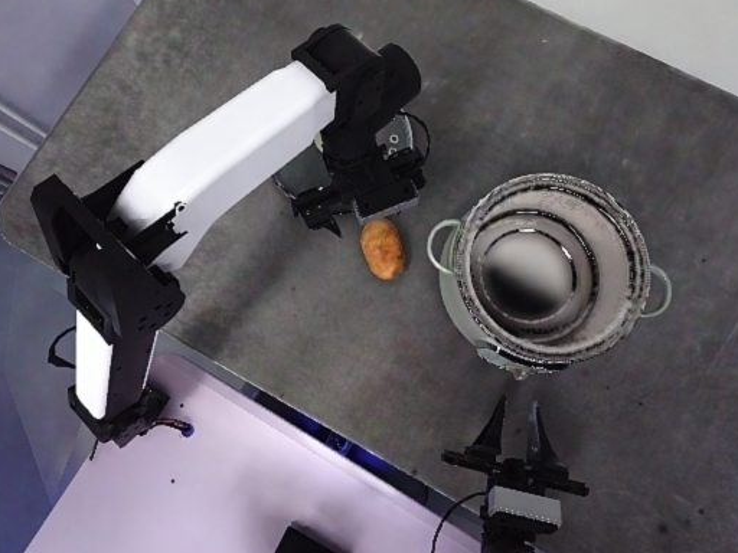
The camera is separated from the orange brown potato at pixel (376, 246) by 0.636 m.
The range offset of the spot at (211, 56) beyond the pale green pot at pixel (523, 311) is 0.108 m.
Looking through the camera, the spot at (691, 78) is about 0.734 m away.
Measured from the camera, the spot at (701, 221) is 0.700 m away.
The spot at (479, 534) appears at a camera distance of 1.338 m.
